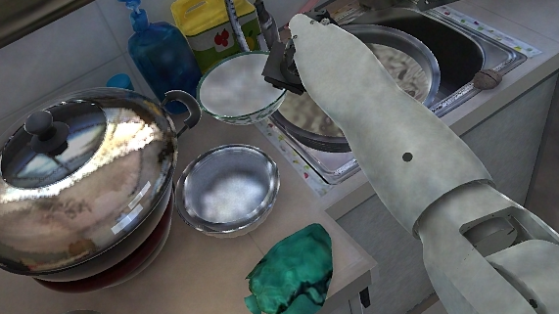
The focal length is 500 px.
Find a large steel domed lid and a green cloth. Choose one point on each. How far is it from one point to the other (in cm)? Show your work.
Large steel domed lid: pixel (116, 148), depth ≈ 71.5 cm
Green cloth: pixel (283, 284), depth ≈ 74.3 cm
Offset across the image ≈ 31.7 cm
Depth offset = 74.3 - 71.5 = 2.8 cm
Total distance = √(offset across the image² + depth offset²) = √(31.7² + 2.8²) = 31.8 cm
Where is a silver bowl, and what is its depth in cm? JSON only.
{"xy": [255, 224], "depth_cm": 79.3}
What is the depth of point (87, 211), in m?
0.67
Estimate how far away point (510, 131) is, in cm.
105.6
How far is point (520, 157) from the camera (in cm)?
115.8
